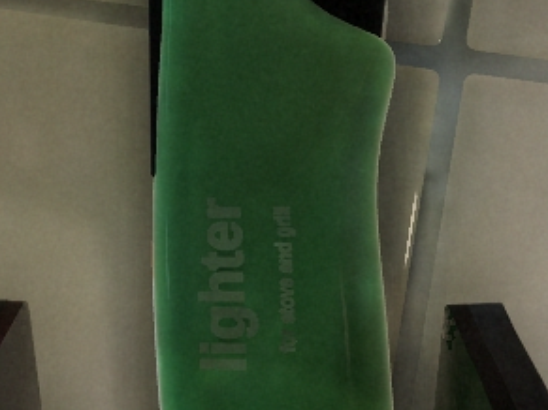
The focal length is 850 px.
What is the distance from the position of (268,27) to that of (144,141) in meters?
0.037

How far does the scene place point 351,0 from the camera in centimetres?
12.8

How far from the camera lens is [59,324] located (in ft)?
0.494

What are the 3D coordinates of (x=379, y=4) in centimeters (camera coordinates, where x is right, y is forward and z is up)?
(1.6, 12.8, 3.0)

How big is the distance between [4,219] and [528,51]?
0.096 meters

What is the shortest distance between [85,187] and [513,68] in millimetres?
76

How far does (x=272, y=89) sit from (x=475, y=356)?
0.158ft

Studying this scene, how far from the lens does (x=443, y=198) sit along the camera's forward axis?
143 mm

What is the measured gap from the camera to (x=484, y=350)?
3.94 inches

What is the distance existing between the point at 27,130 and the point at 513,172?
8.5cm

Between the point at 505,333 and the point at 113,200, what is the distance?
0.246 ft

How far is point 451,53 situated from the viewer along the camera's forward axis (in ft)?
0.471

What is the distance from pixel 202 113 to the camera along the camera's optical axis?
0.405 feet

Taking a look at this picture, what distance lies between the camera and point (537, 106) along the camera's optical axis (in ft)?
0.462

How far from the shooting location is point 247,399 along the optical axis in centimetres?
12.1

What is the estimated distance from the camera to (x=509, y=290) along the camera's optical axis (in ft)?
0.461

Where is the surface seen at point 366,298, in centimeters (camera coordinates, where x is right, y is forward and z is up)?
(1.3, 12.2, -1.3)

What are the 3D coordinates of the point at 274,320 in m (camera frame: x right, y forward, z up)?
(0.000, 0.121, -0.017)
